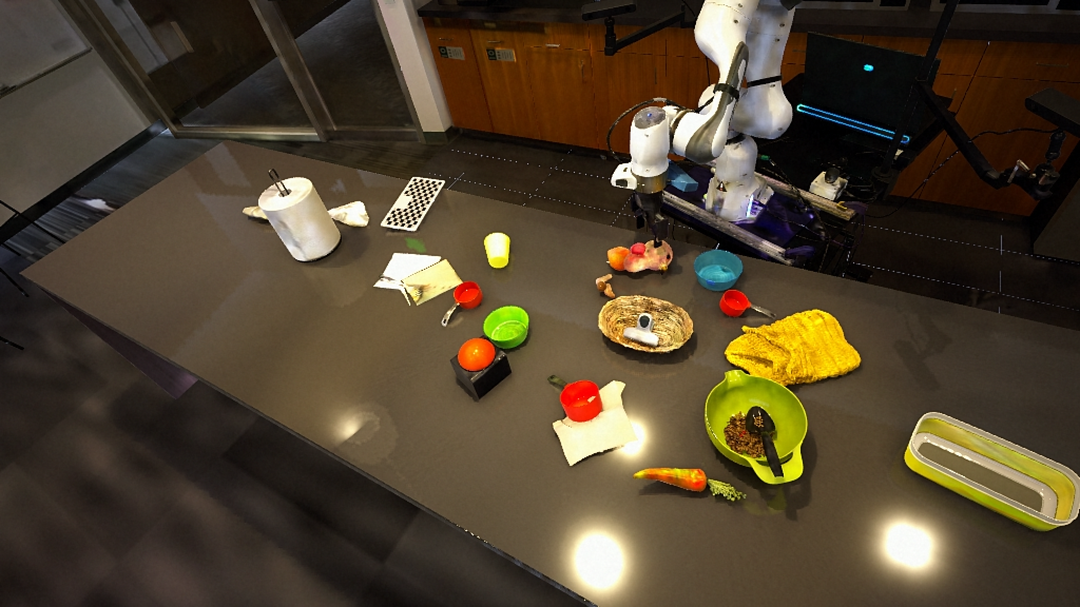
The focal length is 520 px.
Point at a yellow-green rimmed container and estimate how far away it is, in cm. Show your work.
Location: (957, 462)
Endpoints: (981, 504), (1009, 441)
Size in pixels = sqrt((1009 - 981)^2 + (504 - 441)^2) = 69 px
Physical size ≈ 12.4 cm
Depth = focal length * physical size / size in pixels = 520 * 12.4 / 69 = 93.4 cm
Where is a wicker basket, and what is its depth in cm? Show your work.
Location: (679, 340)
Endpoints: (599, 314), (691, 333)
Size in pixels = sqrt((691 - 599)^2 + (333 - 314)^2) = 94 px
Physical size ≈ 22.5 cm
Depth = focal length * physical size / size in pixels = 520 * 22.5 / 94 = 124.5 cm
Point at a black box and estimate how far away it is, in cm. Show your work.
Location: (474, 358)
Endpoints: (463, 382), (498, 347)
Size in pixels = sqrt((498 - 463)^2 + (382 - 347)^2) = 49 px
Physical size ≈ 12.4 cm
Depth = focal length * physical size / size in pixels = 520 * 12.4 / 49 = 131.6 cm
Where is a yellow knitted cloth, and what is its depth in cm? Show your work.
Location: (794, 353)
Endpoints: (734, 363), (844, 338)
Size in pixels = sqrt((844 - 734)^2 + (363 - 338)^2) = 113 px
Physical size ≈ 25.6 cm
Depth = focal length * physical size / size in pixels = 520 * 25.6 / 113 = 117.8 cm
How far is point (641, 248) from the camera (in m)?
1.40
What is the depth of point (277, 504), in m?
2.17
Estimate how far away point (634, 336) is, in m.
1.28
